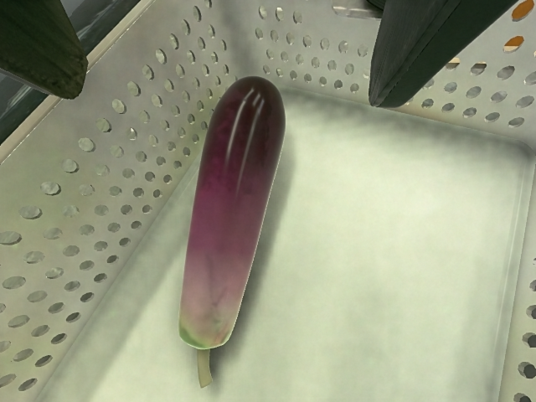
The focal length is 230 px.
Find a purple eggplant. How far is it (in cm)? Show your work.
Location: (229, 252)
Endpoints: (192, 346), (260, 77)
Span in the image = √((260 − 192)² + (346 − 77)²) = 277 px
Real span ≈ 13.8 cm
Depth = focal length × real span / span in the image = 230 × 13.8 / 277 = 11.5 cm
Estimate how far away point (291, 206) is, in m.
0.140
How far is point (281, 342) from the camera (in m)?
0.113
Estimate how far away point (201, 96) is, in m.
0.149
